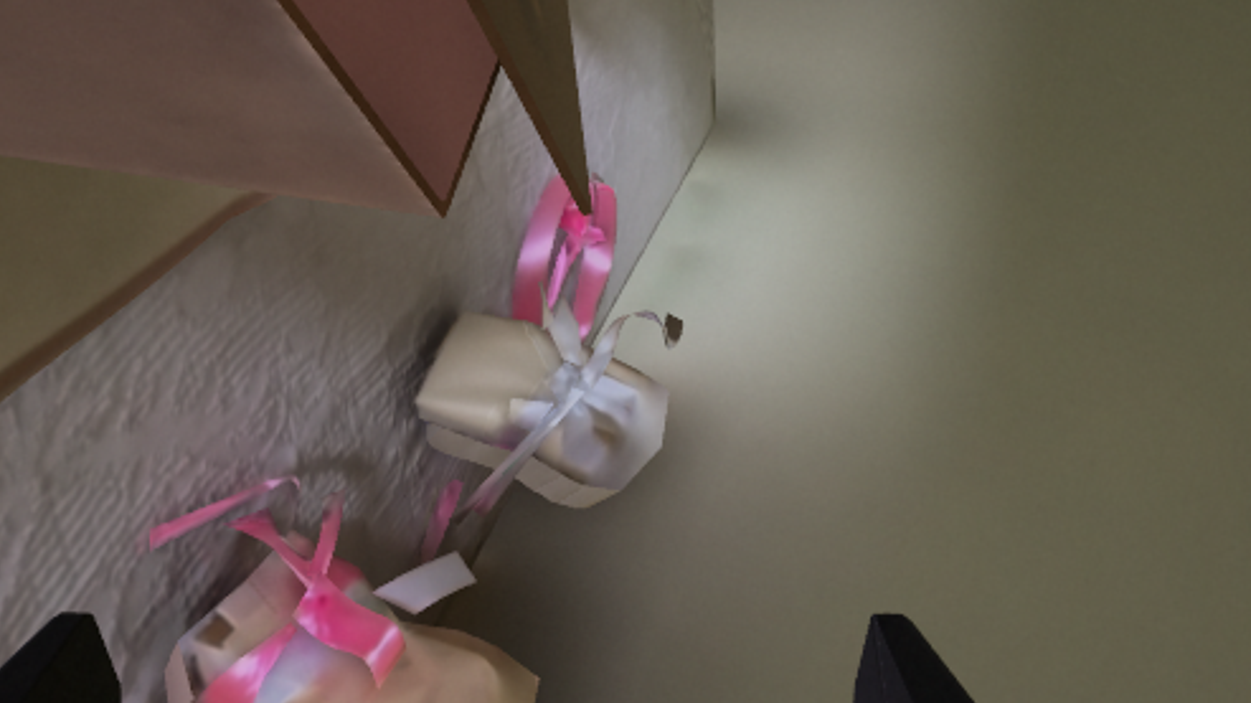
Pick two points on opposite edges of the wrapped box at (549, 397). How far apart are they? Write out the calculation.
True size ≈ 12.2 cm
Endpoints: (426, 434), (641, 371)
Size in the image = √((641 - 426)² + (434 - 371)²) = 224 px
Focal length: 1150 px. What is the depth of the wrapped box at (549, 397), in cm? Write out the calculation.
Distance from the camera = focal length · true size / size in the image = 1150 · 12.2 / 224 = 62.6 cm
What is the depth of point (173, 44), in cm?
15.8
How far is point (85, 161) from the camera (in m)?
0.211
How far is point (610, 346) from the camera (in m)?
0.589
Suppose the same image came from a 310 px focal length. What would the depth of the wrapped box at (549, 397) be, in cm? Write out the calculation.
Distance from the camera = focal length · true size / size in the image = 310 · 12.2 / 224 = 16.9 cm
